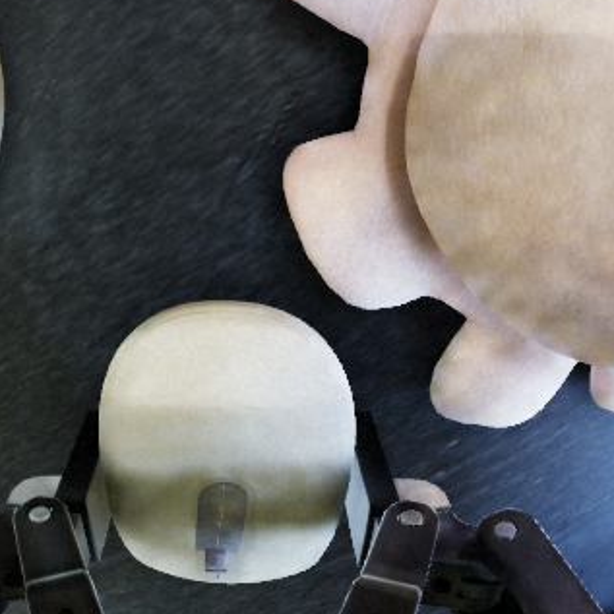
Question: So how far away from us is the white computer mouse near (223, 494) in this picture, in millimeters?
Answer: 120

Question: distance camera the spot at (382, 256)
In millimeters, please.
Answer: 123

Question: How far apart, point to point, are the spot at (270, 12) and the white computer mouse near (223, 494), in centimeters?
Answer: 11.2

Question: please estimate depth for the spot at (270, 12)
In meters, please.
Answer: 0.124

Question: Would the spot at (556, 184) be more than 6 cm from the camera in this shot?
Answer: Yep.

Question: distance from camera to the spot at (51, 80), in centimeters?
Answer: 12.3

